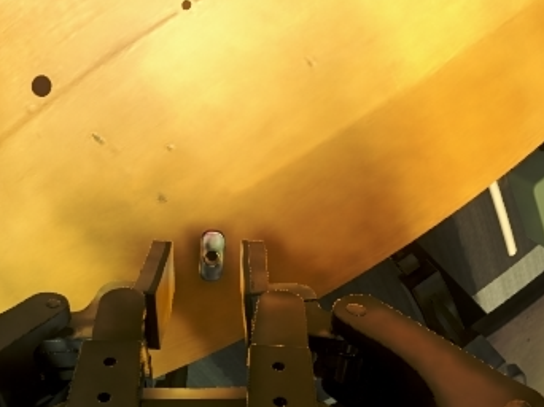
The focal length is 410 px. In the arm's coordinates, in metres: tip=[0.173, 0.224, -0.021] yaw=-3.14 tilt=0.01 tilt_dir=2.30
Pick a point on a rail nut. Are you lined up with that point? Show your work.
Rail nut: at (213, 245)
Spot straight below the gripper: (209, 230)
Offset right in the picture ~ 0.002 m
Offset up in the picture ~ -0.007 m
Picture right, in the arm's axes = (cos(yaw), sin(yaw)) = (cos(-3.14), sin(-3.14)) = (-1.000, -0.002)
Picture up, in the arm's axes = (-sin(yaw), cos(yaw)) = (0.002, -1.000)
Move = offset right * picture right + offset up * picture up = 0.002 * (-1.000, -0.002) + (-0.007) * (0.002, -1.000) = (-0.002, 0.007) m
Target = tip + move = (0.173, 0.224) + (-0.002, 0.007) = (0.171, 0.231) m
Length of the move = sqrt((-0.002)**2 + 0.007**2) = 0.007 m
Lined up (within 0.02 m)? 0.007 < 0.02, so yes
